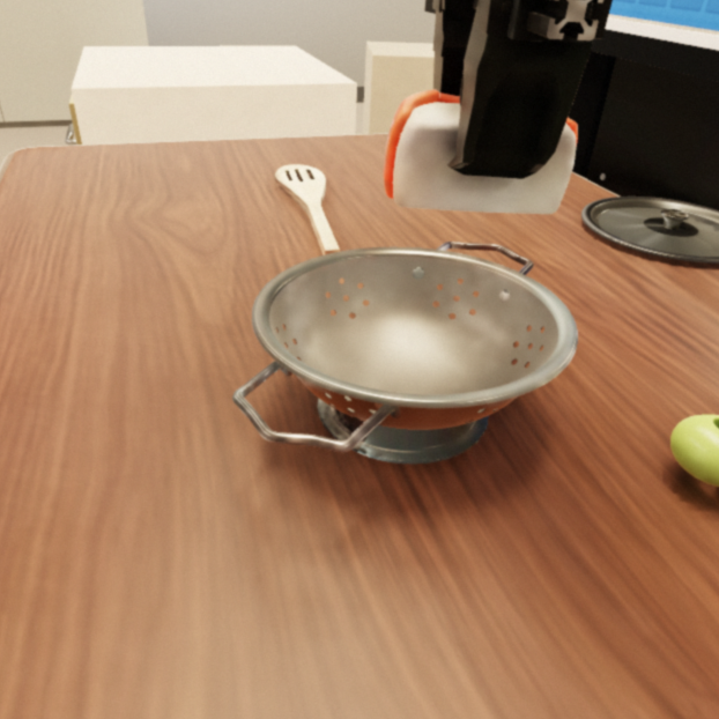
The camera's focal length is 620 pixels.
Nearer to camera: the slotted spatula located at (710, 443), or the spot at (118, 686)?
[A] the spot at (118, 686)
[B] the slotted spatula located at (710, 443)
A
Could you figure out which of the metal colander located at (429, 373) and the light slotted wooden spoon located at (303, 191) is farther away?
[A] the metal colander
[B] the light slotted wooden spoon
B
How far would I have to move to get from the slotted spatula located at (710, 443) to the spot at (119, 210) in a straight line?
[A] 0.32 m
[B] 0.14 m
A
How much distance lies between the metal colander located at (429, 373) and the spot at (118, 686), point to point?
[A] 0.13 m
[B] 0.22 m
A
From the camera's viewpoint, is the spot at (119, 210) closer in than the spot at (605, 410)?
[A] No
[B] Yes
A
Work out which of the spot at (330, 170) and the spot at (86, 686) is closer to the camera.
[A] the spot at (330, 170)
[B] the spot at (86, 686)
B
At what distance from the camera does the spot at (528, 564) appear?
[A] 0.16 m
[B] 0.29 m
A
